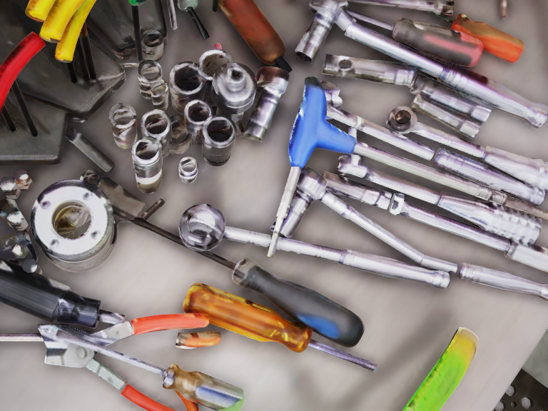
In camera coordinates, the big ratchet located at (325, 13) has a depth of 88cm.
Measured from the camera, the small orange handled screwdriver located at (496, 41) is 90cm away.
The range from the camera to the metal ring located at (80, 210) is 82cm.
